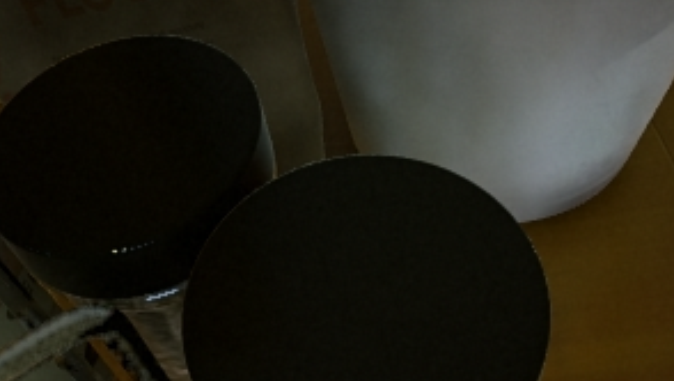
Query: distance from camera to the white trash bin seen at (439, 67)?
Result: about 28.4 cm
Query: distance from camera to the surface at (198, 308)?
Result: about 9.2 cm
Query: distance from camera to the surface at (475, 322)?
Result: about 8.7 cm
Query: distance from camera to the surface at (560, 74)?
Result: about 27.8 cm
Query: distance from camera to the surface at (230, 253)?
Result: about 9.7 cm
